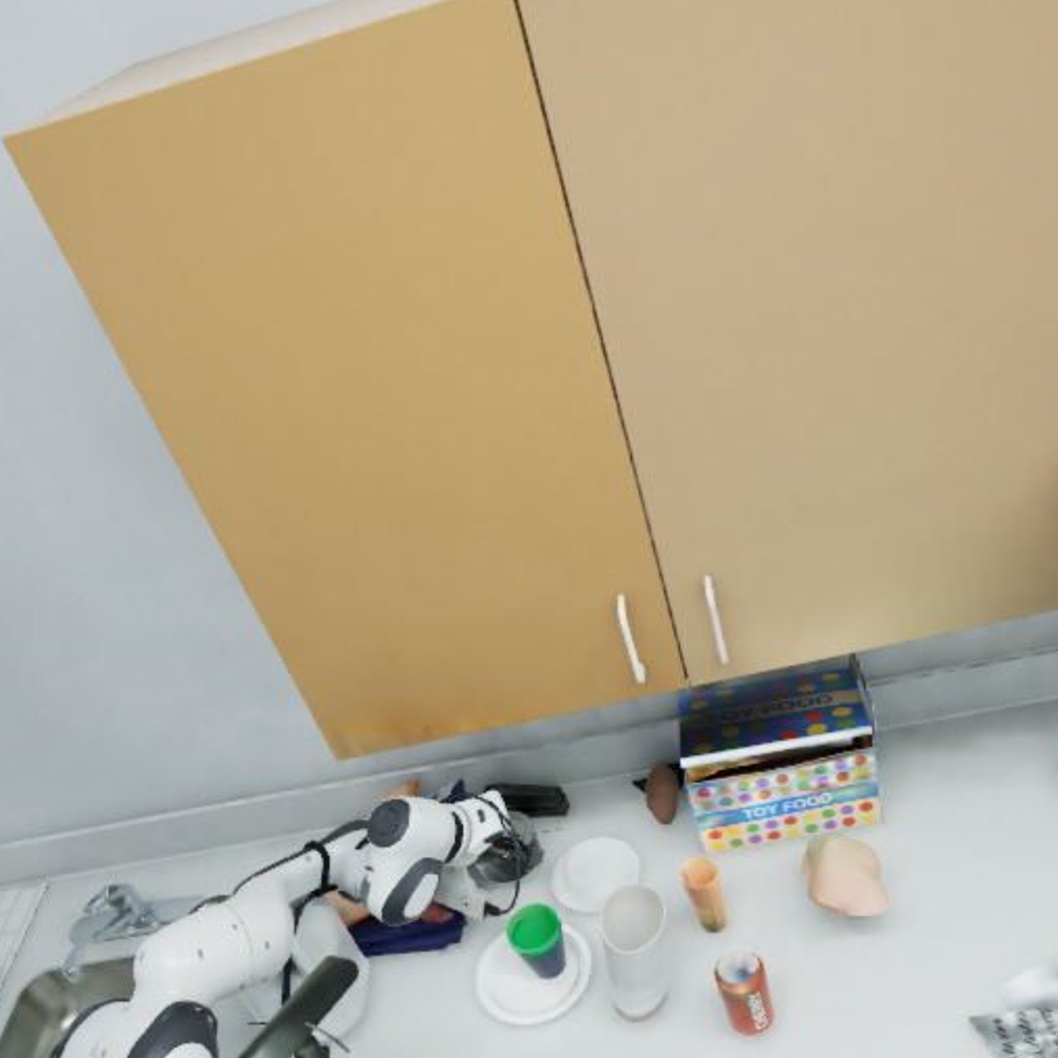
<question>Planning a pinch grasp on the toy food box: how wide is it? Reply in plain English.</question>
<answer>For the toy food box, the width is 0.29 metres.</answer>
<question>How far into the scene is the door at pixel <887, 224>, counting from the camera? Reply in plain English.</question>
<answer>The door at pixel <887, 224> sits 0.99 metres from the camera.</answer>
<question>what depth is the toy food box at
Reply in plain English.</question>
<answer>Along the camera's viewing axis, the toy food box is 1.62 metres out.</answer>
